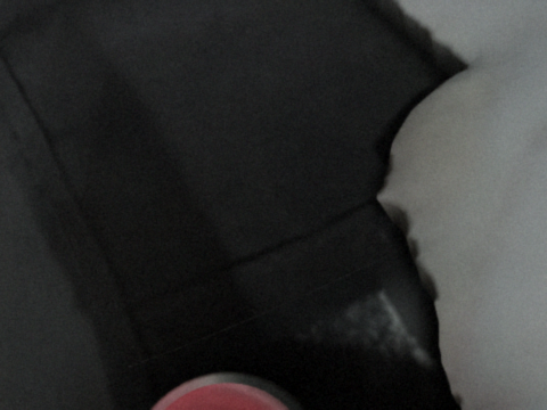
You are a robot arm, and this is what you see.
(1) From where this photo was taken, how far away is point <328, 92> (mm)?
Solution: About 192mm
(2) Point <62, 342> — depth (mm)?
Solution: About 177mm
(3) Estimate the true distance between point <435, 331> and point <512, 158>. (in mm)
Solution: About 54mm
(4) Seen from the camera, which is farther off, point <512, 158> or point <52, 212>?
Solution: Point <52, 212>
